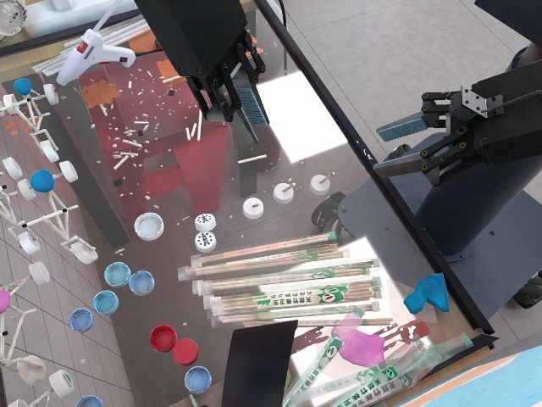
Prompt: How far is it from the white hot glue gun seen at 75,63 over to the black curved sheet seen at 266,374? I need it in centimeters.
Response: 56.1 centimetres.

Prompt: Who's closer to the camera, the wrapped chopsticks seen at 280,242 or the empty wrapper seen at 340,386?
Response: The empty wrapper.

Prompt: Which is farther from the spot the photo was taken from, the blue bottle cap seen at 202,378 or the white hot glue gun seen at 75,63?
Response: The white hot glue gun.

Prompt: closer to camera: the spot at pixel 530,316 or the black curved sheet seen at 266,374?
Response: The black curved sheet seen at 266,374.

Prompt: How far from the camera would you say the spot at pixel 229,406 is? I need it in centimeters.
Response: 51.0 centimetres.

